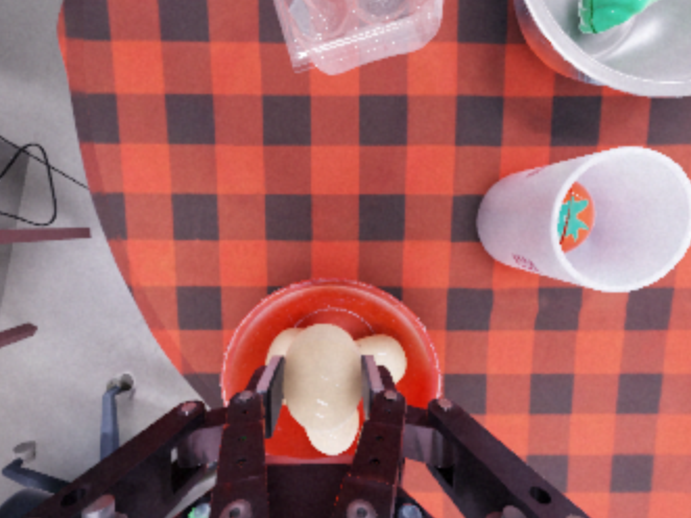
Can you tell if the surface at column 510, row 454 is closer to the camera than the egg seen at column 335, row 354? Yes or no?
=> Yes
How long would a straight line from the white mug seen at column 639, row 232 to the egg seen at column 335, row 354 be, in cm?
=> approx 21.4 cm
depth of the white mug seen at column 639, row 232
I need it in cm.
=> Its depth is about 20.7 cm.
how far away is the surface at column 40, row 224 from the surface at column 90, row 406
I need it in cm.
=> Close to 63.9 cm.
Depth check: which is nearer the camera, the surface at column 40, row 224 or the surface at column 117, row 203?
=> The closer one is the surface at column 117, row 203.
Tell me the distance from the viewpoint to the surface at column 654, row 510. I need it in cm.
=> 31.2 cm, roughly.
Between the surface at column 174, row 385 and the surface at column 654, row 510, what's the distance, in cm?
=> I get 118.2 cm.
